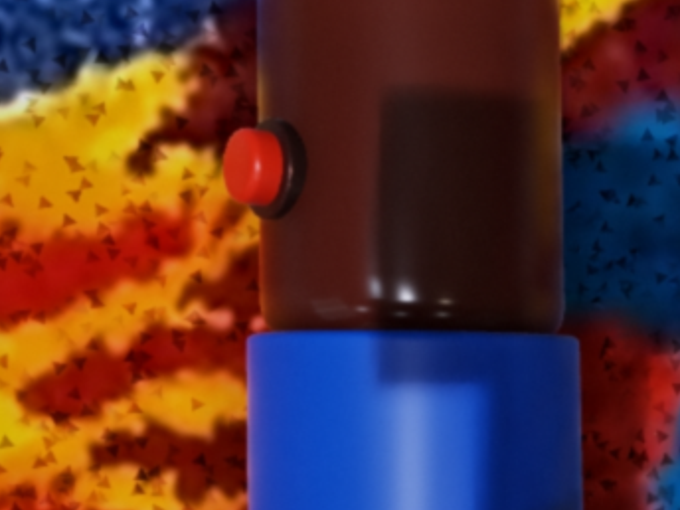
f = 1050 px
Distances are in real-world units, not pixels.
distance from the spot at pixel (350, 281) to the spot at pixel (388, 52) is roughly 2.7 cm
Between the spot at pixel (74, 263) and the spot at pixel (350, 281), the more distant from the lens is the spot at pixel (74, 263).
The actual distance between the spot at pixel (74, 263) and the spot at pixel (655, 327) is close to 9.4 cm.
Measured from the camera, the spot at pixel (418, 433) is 11.8 cm away.
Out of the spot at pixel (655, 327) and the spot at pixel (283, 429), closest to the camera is the spot at pixel (283, 429).
